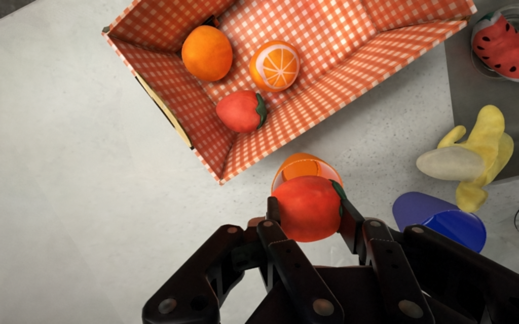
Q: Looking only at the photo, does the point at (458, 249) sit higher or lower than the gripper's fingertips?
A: lower
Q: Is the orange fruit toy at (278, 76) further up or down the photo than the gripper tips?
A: up
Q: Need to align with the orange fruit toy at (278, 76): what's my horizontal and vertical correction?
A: left by 0.014 m, up by 0.100 m
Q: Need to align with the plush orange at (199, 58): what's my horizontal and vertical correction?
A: left by 0.098 m, up by 0.116 m
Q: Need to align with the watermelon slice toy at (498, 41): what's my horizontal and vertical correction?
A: right by 0.334 m, up by 0.161 m
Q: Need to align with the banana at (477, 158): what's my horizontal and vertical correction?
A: right by 0.200 m, up by 0.014 m
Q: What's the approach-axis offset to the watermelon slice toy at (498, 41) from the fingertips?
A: ~0.251 m
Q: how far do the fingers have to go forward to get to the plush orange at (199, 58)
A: ~0.112 m
